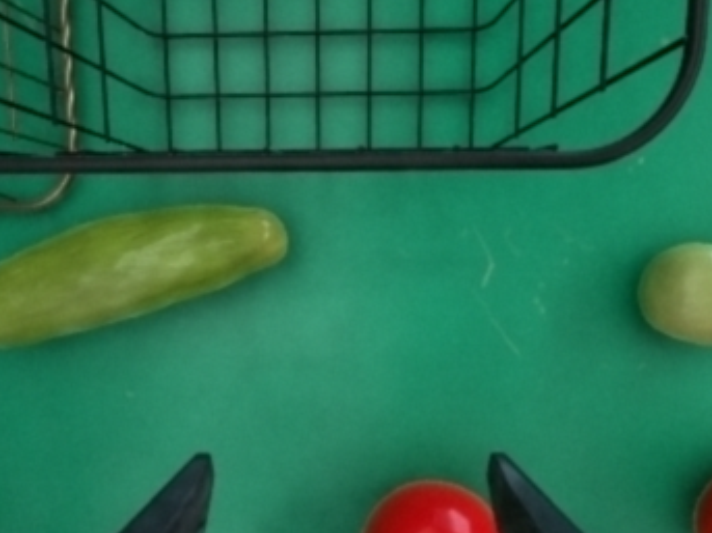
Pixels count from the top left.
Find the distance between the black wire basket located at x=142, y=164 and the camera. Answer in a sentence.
The black wire basket located at x=142, y=164 has a depth from the camera of 13.8 cm.

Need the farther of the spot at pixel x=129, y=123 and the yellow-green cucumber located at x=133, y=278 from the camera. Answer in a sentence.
Between the spot at pixel x=129, y=123 and the yellow-green cucumber located at x=133, y=278, the object deeper in the scene is the spot at pixel x=129, y=123.

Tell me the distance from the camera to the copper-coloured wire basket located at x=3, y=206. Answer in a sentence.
Measured from the camera, the copper-coloured wire basket located at x=3, y=206 is 26.2 cm away.

